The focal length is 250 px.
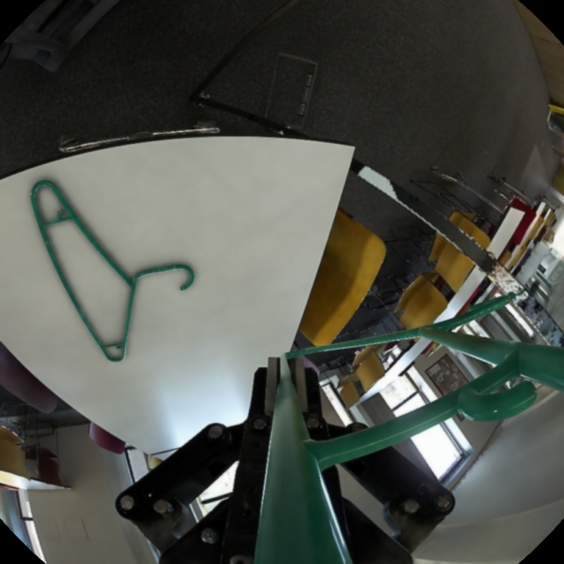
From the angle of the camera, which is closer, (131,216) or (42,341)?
(131,216)

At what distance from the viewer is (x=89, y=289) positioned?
34.0 cm

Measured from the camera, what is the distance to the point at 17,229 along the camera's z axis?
0.694ft

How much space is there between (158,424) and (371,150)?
1.752 meters

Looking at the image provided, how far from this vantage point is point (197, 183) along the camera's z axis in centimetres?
32.3

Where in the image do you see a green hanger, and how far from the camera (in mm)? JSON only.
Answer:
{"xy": [305, 521], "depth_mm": 15}

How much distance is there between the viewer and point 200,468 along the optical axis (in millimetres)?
74

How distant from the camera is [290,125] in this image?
39.80 inches

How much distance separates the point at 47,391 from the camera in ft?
1.560

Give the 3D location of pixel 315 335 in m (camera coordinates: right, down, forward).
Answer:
(0.121, 0.196, 0.899)

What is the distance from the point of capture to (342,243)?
75.3cm

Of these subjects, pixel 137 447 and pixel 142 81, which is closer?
pixel 142 81

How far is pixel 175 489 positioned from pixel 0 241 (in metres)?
0.418

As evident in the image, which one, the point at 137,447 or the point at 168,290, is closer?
the point at 168,290

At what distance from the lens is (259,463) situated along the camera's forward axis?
76 mm

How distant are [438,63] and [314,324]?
1.787 metres

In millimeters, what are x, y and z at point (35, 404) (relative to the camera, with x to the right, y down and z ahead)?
(-698, 346, 411)

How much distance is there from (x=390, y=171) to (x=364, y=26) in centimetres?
95.8
